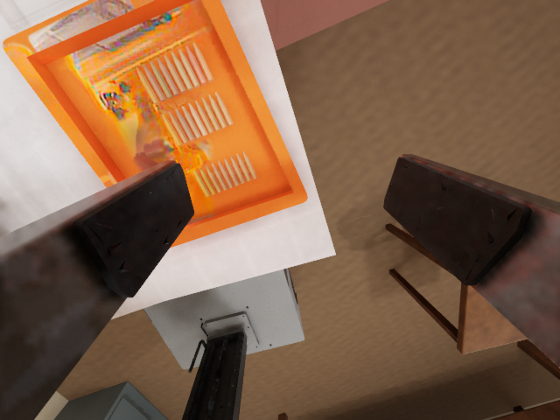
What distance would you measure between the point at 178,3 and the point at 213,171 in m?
0.09

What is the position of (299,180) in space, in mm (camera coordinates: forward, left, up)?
(126, -14, 20)

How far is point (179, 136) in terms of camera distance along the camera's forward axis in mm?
120

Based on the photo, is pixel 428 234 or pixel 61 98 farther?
pixel 61 98

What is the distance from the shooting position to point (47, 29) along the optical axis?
95 millimetres

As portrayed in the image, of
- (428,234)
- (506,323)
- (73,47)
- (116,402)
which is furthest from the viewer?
(116,402)

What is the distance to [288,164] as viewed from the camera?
122 mm

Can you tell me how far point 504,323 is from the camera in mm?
632

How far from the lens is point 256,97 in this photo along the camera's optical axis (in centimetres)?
10.9

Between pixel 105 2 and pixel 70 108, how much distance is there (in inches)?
2.38

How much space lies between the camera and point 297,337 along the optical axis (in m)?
0.76

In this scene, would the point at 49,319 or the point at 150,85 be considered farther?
the point at 150,85

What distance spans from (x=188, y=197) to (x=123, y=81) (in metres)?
0.10

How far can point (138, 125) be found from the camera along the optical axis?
118 millimetres

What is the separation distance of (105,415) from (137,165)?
6.040 feet

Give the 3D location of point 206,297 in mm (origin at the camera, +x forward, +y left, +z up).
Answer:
(676, 271, -326)

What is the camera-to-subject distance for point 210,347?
25.60 inches

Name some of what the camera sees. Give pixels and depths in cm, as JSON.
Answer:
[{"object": "orange tool tray", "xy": [65, 66], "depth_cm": 10.7}]
